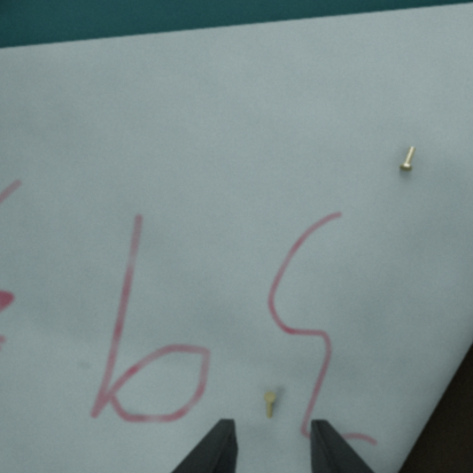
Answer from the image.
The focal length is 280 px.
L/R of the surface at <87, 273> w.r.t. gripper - left
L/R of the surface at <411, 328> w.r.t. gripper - right
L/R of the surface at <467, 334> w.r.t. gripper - right
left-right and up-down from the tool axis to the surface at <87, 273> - left by 0.072 m; up by 0.047 m
